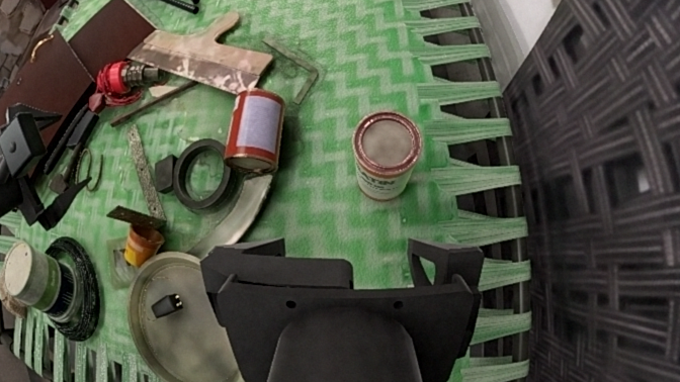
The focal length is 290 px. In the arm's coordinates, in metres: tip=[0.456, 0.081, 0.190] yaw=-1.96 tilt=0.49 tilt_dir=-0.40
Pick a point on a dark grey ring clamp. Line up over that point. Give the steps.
Dark grey ring clamp: pixel (170, 182)
Where the gripper would land: (346, 246)
Error right in the image ≈ -0.270 m
Error up in the image ≈ 0.081 m
Image right, in the arm's axes = (cos(yaw), sin(yaw)) = (cos(-1.96), sin(-1.96)) = (-0.379, -0.925)
Image up, in the arm's axes = (-sin(yaw), cos(yaw)) = (0.925, -0.379)
Move = error right · image right + error up · image up = -0.270 · (-0.379, -0.925) + 0.081 · (0.925, -0.379) = (0.177, 0.219) m
Goal = tip + move = (0.456, 0.081) + (0.177, 0.219) = (0.633, 0.300) m
Length of the move = √(0.177² + 0.219²) = 0.282 m
Already lined up (within 0.02 m)? 0.282 ≥ 0.02, so no
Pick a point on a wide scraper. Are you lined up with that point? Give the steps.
Wide scraper: pixel (224, 75)
Where the gripper would land: (346, 246)
Error right in the image ≈ -0.208 m
Error up in the image ≈ 0.270 m
Image right, in the arm's axes = (cos(yaw), sin(yaw)) = (cos(-1.96), sin(-1.96)) = (-0.379, -0.925)
Image up, in the arm's axes = (-sin(yaw), cos(yaw)) = (0.925, -0.379)
Move = error right · image right + error up · image up = -0.208 · (-0.379, -0.925) + 0.270 · (0.925, -0.379) = (0.329, 0.090) m
Goal = tip + move = (0.456, 0.081) + (0.329, 0.090) = (0.785, 0.171) m
Length of the move = √(0.329² + 0.090²) = 0.341 m
Lined up (within 0.02 m)? 0.341 ≥ 0.02, so no
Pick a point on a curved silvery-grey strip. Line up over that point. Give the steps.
Curved silvery-grey strip: pixel (247, 205)
Where the gripper would land: (346, 246)
Error right in the image ≈ -0.136 m
Error up in the image ≈ 0.051 m
Image right, in the arm's axes = (cos(yaw), sin(yaw)) = (cos(-1.96), sin(-1.96)) = (-0.379, -0.925)
Image up, in the arm's axes = (-sin(yaw), cos(yaw)) = (0.925, -0.379)
Move = error right · image right + error up · image up = -0.136 · (-0.379, -0.925) + 0.051 · (0.925, -0.379) = (0.099, 0.106) m
Goal = tip + move = (0.456, 0.081) + (0.099, 0.106) = (0.555, 0.187) m
Length of the move = √(0.099² + 0.106²) = 0.145 m
Already lined up (within 0.02 m)? 0.145 ≥ 0.02, so no
